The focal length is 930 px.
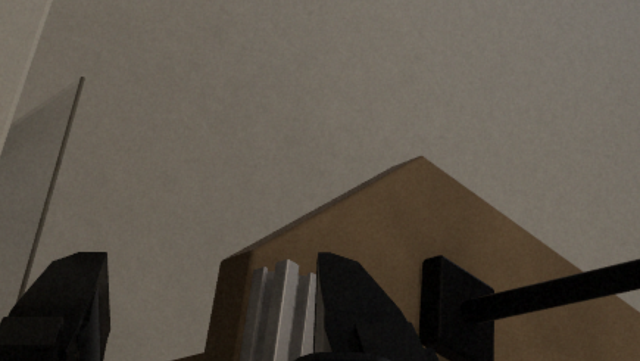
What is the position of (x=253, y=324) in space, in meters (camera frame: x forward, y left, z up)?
(0.354, 0.026, -0.055)

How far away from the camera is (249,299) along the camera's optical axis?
1.193ft

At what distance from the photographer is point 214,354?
362 mm

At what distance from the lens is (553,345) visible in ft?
1.717

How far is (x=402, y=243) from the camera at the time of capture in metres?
0.450

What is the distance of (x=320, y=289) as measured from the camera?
0.201 meters

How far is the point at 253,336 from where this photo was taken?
35.2 centimetres

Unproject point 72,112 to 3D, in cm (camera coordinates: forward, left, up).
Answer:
(26.3, 7.2, 2.0)

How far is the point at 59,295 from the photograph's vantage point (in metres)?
0.189

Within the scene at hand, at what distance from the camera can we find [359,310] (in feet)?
0.628

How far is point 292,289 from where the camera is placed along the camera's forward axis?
0.355 meters

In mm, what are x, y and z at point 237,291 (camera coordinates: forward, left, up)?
(370, 33, -44)
